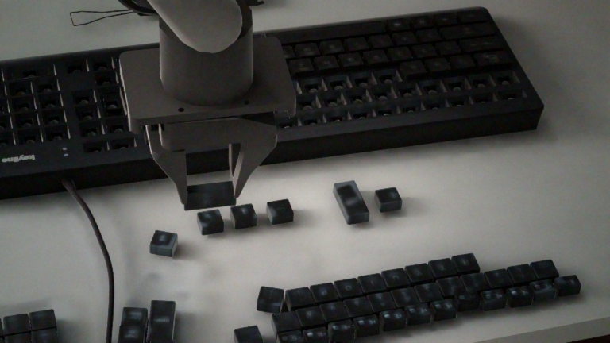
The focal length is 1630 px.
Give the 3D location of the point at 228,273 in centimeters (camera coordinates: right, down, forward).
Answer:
(-5.1, 6.7, 107.6)

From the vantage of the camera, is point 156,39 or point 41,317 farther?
point 156,39

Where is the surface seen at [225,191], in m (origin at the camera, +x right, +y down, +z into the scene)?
(-0.052, 0.013, 1.066)

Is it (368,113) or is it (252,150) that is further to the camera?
(368,113)

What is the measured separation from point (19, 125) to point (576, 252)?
399mm

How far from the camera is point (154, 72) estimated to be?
100.6 cm

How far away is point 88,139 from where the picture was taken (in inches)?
44.76

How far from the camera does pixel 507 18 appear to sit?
1.299m

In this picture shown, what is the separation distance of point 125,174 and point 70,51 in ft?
0.520

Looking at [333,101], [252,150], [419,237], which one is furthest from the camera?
[333,101]

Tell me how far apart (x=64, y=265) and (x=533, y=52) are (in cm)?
41.7

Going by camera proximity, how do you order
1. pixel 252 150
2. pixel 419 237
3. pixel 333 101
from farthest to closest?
pixel 333 101 → pixel 419 237 → pixel 252 150

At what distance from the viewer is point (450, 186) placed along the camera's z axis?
114.9cm

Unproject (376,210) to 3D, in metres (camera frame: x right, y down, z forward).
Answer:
(0.049, 0.027, 1.128)

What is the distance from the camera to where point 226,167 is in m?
1.147

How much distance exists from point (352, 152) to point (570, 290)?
19.4 cm

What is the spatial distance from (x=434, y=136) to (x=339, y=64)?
9.6 cm

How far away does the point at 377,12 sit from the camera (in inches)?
51.08

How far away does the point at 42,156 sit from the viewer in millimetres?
1121

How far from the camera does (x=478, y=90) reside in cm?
119.6

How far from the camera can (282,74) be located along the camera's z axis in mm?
1008

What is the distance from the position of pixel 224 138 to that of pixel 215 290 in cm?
11.9
